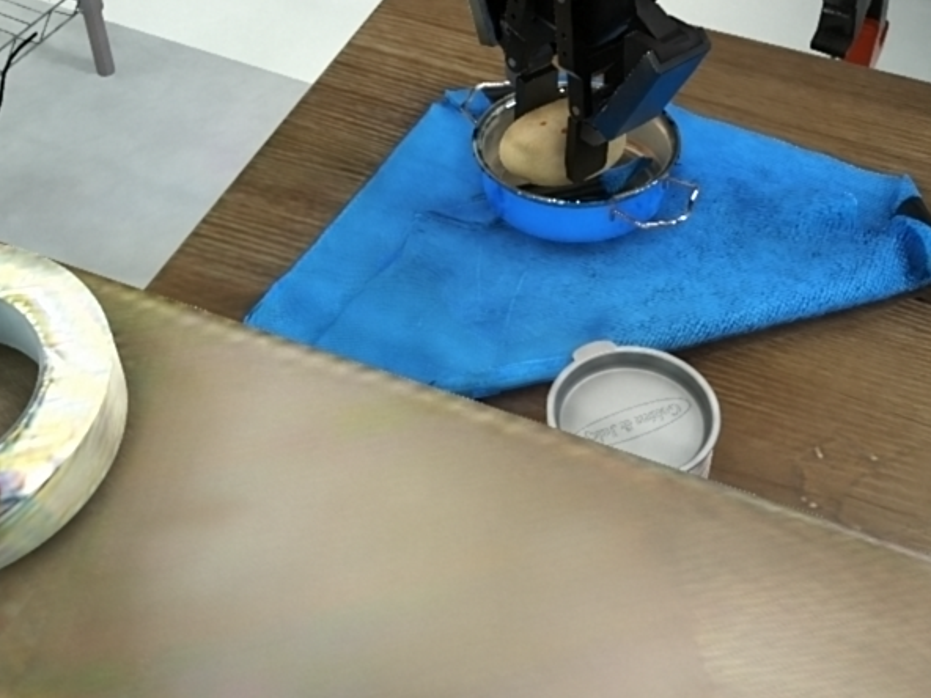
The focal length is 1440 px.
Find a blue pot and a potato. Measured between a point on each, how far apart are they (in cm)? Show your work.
Blue pot: pixel (593, 219), depth ~ 65.6 cm
Potato: pixel (544, 135), depth ~ 65.7 cm
Offset in the image plane ~ 4.4 cm
Depth offset = 65.7 - 65.6 = 0.1 cm
Total distance = sqrt(offset in the image plane**2 + depth offset**2) = sqrt(4.4**2 + 0.1**2) = 4.4 cm
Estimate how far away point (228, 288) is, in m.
0.666
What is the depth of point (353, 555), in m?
0.414
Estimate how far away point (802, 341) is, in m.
0.642
